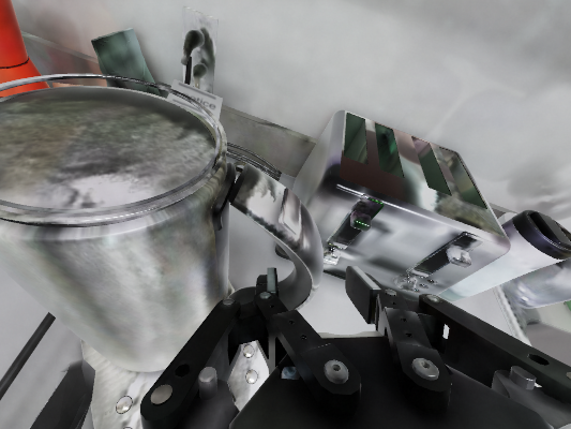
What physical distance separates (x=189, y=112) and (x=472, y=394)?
0.180 metres

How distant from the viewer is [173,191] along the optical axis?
0.093 meters

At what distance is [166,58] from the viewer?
1.352ft

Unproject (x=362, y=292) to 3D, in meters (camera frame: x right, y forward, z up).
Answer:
(0.045, 0.138, -0.046)

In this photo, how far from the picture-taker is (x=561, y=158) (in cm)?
41.6

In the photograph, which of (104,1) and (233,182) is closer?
(233,182)

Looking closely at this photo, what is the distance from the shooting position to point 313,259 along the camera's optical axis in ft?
0.468

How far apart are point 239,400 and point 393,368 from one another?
22.5 cm

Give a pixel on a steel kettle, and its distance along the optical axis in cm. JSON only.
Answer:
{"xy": [156, 172], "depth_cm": 9.7}

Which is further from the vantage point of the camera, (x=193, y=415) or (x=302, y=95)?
(x=302, y=95)

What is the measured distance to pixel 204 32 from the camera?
14.54 inches

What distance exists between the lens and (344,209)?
276 mm

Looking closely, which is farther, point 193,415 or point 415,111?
point 415,111

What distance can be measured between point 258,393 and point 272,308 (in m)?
0.041

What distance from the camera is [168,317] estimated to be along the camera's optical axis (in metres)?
0.143

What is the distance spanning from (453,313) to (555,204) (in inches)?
23.25

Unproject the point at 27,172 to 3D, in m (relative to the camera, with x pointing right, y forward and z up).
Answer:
(-0.096, 0.078, 0.016)

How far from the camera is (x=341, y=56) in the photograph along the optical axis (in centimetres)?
36.5
